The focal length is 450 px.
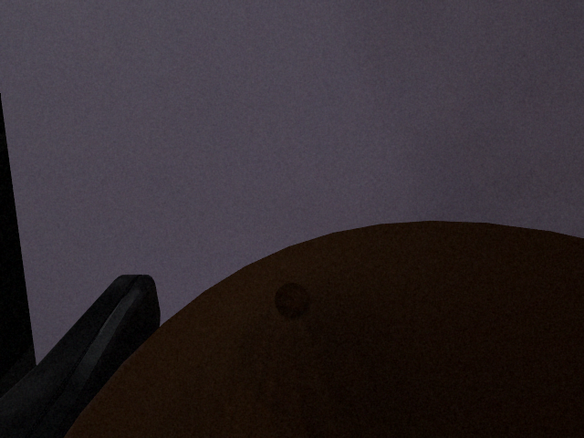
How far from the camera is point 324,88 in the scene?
0.421 meters

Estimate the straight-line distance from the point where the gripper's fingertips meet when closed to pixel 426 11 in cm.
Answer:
36.0

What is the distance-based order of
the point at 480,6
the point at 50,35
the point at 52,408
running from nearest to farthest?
the point at 52,408
the point at 480,6
the point at 50,35

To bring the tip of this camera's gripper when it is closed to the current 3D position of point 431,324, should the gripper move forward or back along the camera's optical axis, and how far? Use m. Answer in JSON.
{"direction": "back", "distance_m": 0.038}

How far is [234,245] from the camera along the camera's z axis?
1.756 feet

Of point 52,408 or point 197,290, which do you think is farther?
point 197,290

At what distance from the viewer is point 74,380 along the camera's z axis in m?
0.060

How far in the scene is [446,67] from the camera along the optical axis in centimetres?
39.2

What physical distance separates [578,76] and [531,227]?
0.493ft

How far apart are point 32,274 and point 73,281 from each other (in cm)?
6.1

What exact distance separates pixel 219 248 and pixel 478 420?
508 mm

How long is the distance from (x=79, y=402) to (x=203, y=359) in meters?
0.024

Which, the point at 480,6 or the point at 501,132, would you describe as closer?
the point at 480,6

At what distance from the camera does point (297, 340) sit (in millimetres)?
213

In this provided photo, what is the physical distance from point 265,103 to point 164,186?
0.513 feet

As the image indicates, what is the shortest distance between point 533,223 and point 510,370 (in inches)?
18.65

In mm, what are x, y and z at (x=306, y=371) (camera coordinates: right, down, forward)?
(4, 46, 136)

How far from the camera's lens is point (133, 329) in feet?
0.248

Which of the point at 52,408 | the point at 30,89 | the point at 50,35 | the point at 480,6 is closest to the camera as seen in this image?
the point at 52,408

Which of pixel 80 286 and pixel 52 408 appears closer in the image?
pixel 52 408

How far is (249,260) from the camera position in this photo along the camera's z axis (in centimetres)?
54.3

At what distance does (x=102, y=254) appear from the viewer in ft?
1.902

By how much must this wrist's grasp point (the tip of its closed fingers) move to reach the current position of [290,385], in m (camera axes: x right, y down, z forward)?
(0.001, 0.019, 0.023)

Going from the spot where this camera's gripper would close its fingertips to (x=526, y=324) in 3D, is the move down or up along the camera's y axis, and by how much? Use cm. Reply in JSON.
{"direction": "up", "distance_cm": 1.6}

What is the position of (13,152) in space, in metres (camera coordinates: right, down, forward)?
(-0.322, -0.076, 0.521)

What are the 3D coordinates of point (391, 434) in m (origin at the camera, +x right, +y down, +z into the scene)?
(0.014, 0.031, 0.065)

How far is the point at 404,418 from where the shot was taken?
0.213ft
